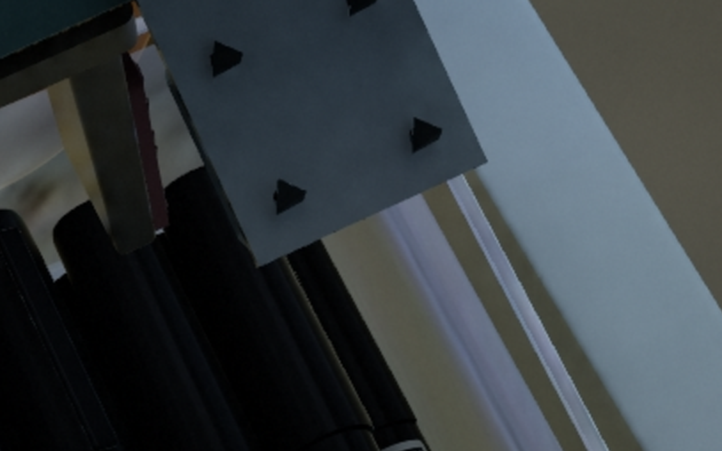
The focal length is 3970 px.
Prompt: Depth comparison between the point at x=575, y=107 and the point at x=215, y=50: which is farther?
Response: I think the point at x=575, y=107.

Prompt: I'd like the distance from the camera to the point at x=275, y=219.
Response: About 0.42 m.

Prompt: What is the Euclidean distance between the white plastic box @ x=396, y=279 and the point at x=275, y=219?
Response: Estimated: 0.13 m.

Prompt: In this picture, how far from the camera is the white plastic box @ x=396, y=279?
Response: Its depth is about 0.55 m.

